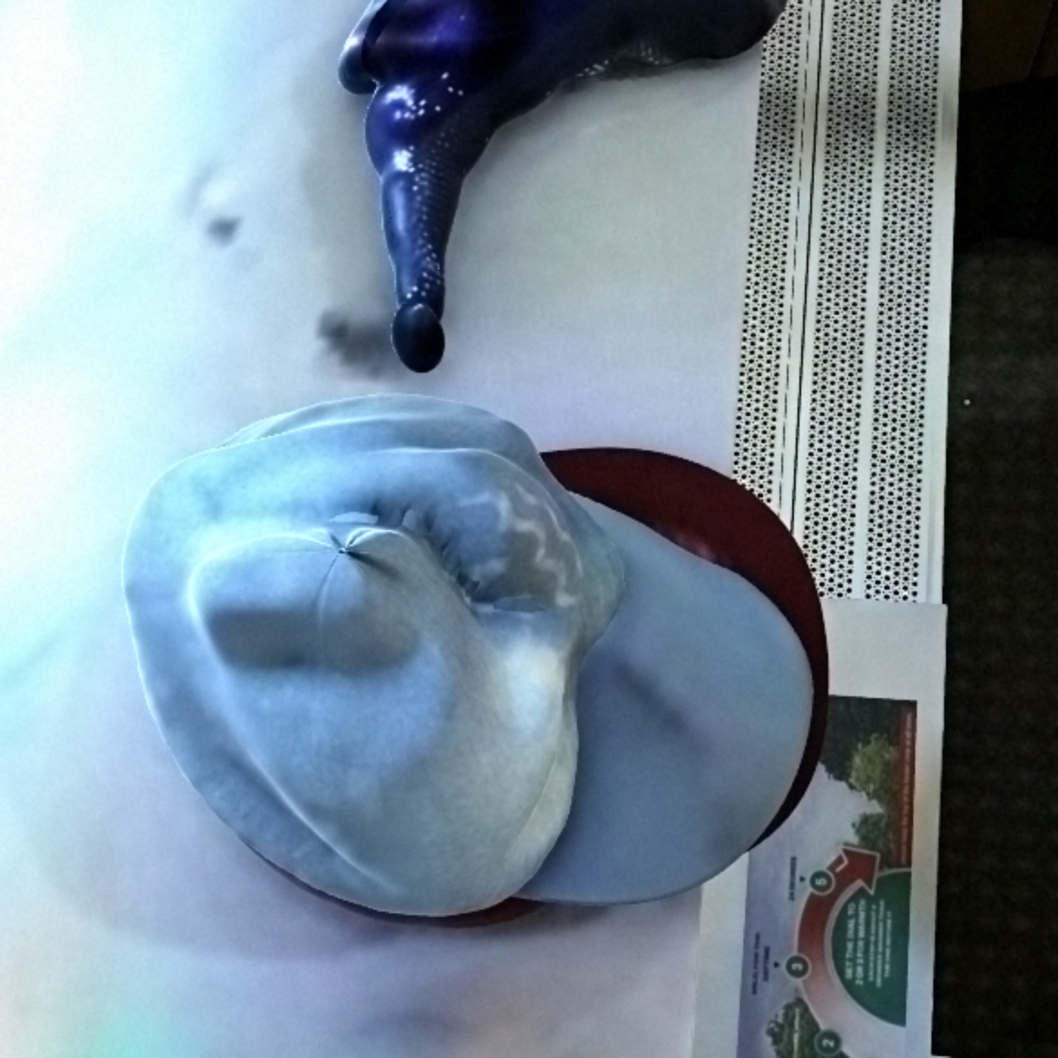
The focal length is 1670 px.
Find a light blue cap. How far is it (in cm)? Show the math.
Location: (601, 662)
Edge pixels: (153, 481), (726, 867)
Size in the image = √((726 − 153)² + (867 − 481)²) = 691 px
Actual size ≈ 25.1 cm
Distance from the camera = focal length × actual size ÷ size in the image = 1670 × 25.1 ÷ 691 = 60.7 cm
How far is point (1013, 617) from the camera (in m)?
1.432
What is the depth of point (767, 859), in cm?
81.0
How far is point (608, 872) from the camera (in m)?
0.608
